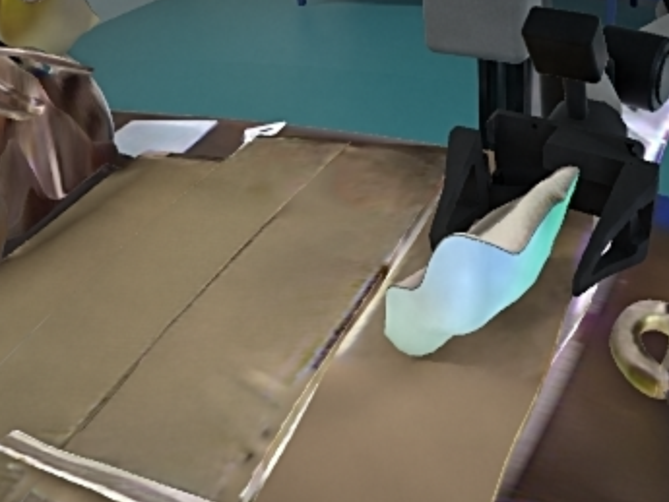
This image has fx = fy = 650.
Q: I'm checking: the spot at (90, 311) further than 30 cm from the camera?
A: Yep
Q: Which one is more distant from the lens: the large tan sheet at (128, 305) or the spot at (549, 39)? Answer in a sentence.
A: From the camera's viewpoint, the farther of the large tan sheet at (128, 305) and the spot at (549, 39) is the large tan sheet at (128, 305).
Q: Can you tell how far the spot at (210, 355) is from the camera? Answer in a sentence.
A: The picture puts the spot at (210, 355) at a depth of 35.1 cm.
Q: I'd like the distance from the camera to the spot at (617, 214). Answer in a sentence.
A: The distance from the camera to the spot at (617, 214) is 32.3 cm.
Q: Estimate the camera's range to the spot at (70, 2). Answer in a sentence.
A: The distance from the camera to the spot at (70, 2) comes out to 49.9 cm.
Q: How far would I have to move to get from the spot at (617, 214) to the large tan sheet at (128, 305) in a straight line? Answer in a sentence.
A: distance from the spot at (617, 214) to the large tan sheet at (128, 305) is roughly 30.0 cm
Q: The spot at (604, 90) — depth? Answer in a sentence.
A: Measured from the camera, the spot at (604, 90) is 40.1 cm away.
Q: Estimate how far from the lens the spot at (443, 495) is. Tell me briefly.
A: The spot at (443, 495) is at a depth of 25.6 cm.
